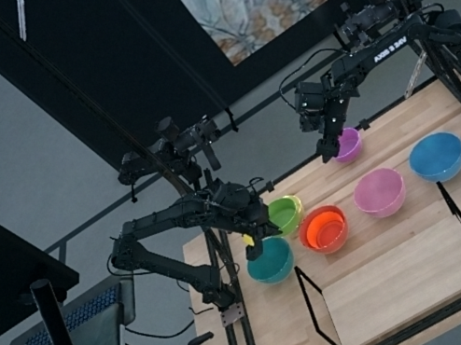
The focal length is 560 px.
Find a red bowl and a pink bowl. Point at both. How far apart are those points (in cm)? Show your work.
Red bowl: at (332, 246), depth ≈ 154.9 cm
Pink bowl: at (378, 191), depth ≈ 162.6 cm
Offset across the image ≈ 20.9 cm
Depth offset = 162.6 - 154.9 = 7.7 cm
Straight-line distance = sqrt(offset across the image^2 + depth offset^2) = sqrt(20.9^2 + 7.7^2) = 22.3 cm
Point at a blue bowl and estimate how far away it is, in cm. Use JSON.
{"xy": [433, 155], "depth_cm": 158.6}
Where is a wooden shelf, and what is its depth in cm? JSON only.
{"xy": [395, 276], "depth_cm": 140.5}
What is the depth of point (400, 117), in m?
1.76
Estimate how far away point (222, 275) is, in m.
1.80
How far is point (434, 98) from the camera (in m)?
1.73
